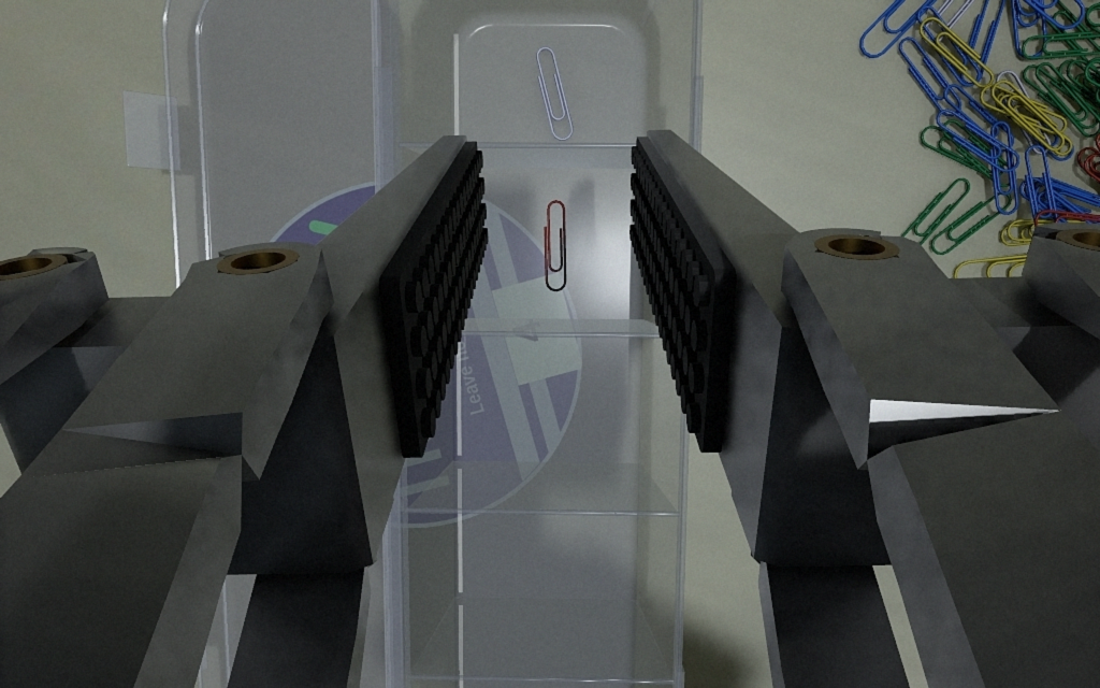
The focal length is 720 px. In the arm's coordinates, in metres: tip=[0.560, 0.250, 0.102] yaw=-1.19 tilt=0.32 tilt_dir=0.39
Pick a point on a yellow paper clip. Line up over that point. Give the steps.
Yellow paper clip: at (1035, 112)
Spot straight below the gripper: (560, 223)
Offset right in the image ~ 0.160 m
Offset up in the image ~ 0.033 m
Image right, in the arm's axes = (cos(yaw), sin(yaw)) = (cos(-1.19), sin(-1.19)) = (0.372, -0.928)
Image up, in the arm's axes = (-sin(yaw), cos(yaw)) = (0.928, 0.372)
Move = offset right * image right + offset up * image up = 0.160 * (0.372, -0.928) + 0.033 * (0.928, 0.372) = (0.090, -0.136) m
New position = tip + move = (0.560, 0.250) + (0.090, -0.136) = (0.650, 0.114) m
Length of the move = sqrt(0.090**2 + (-0.136)**2) = 0.163 m
Lined up to begin with (within 0.02 m)? 0.163 >= 0.02, so no
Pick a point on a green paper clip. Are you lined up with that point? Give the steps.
Green paper clip: at (1057, 99)
Spot straight below the gripper: (560, 223)
Offset right in the image ~ 0.171 m
Offset up in the image ~ 0.038 m
Image right, in the arm's axes = (cos(yaw), sin(yaw)) = (cos(-1.19), sin(-1.19)) = (0.372, -0.928)
Image up, in the arm's axes = (-sin(yaw), cos(yaw)) = (0.928, 0.372)
Move = offset right * image right + offset up * image up = 0.171 * (0.372, -0.928) + 0.038 * (0.928, 0.372) = (0.099, -0.145) m
New position = tip + move = (0.560, 0.250) + (0.099, -0.145) = (0.659, 0.105) m
Length of the move = sqrt(0.099**2 + (-0.145)**2) = 0.176 m
Lined up (within 0.02 m)? 0.176 >= 0.02, so no
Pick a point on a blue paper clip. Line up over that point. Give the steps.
Blue paper clip: at (1035, 202)
Spot straight below the gripper: (560, 223)
Offset right in the image ~ 0.163 m
Offset up in the image ~ 0.004 m
Image right, in the arm's axes = (cos(yaw), sin(yaw)) = (cos(-1.19), sin(-1.19)) = (0.372, -0.928)
Image up, in the arm's axes = (-sin(yaw), cos(yaw)) = (0.928, 0.372)
Move = offset right * image right + offset up * image up = 0.163 * (0.372, -0.928) + 0.004 * (0.928, 0.372) = (0.064, -0.150) m
New position = tip + move = (0.560, 0.250) + (0.064, -0.150) = (0.624, 0.100) m
Length of the move = sqrt(0.064**2 + (-0.150)**2) = 0.163 m
Lined up to begin with (within 0.02 m)? 0.163 >= 0.02, so no
